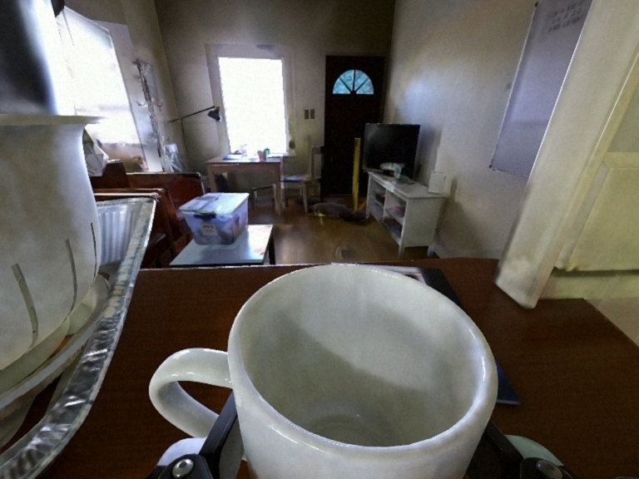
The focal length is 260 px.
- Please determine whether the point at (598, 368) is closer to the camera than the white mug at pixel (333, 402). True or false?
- False
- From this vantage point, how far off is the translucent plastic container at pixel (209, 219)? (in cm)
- 165.2 centimeters
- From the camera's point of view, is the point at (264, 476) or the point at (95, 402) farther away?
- The point at (95, 402)
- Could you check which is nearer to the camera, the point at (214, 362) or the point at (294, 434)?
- The point at (294, 434)
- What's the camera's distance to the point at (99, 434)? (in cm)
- 14.5 centimeters
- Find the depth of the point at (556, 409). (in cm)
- 15.8 centimeters
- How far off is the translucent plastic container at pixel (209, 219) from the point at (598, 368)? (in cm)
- 174.4 centimeters
